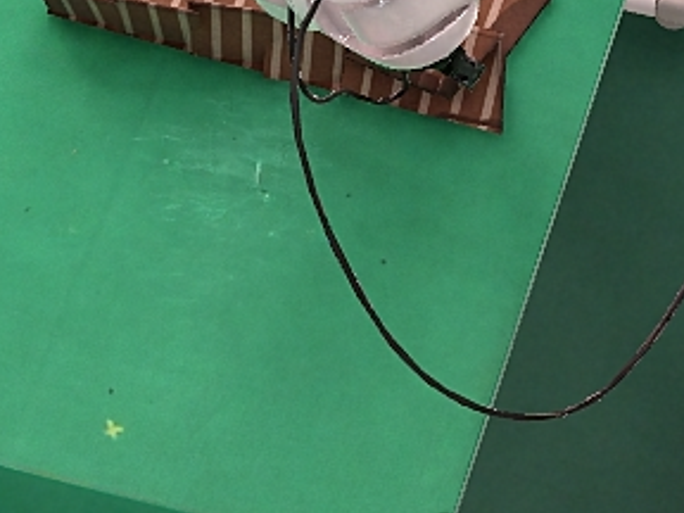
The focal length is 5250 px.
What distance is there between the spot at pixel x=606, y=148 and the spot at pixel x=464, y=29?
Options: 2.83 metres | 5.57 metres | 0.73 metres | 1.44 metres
1.44 metres
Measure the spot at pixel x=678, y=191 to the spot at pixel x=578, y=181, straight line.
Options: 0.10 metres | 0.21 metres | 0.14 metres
0.10 metres
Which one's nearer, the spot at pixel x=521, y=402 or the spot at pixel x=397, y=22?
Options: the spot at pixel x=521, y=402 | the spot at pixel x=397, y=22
the spot at pixel x=397, y=22
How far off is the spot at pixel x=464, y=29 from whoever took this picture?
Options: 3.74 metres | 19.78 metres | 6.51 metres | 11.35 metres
3.74 metres
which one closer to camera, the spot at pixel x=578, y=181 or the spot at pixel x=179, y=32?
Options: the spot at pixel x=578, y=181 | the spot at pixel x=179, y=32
the spot at pixel x=179, y=32
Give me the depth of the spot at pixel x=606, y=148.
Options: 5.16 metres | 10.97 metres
5.16 metres
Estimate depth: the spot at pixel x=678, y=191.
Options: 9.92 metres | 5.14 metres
5.14 metres
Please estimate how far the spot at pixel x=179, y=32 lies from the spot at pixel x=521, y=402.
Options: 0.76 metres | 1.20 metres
0.76 metres
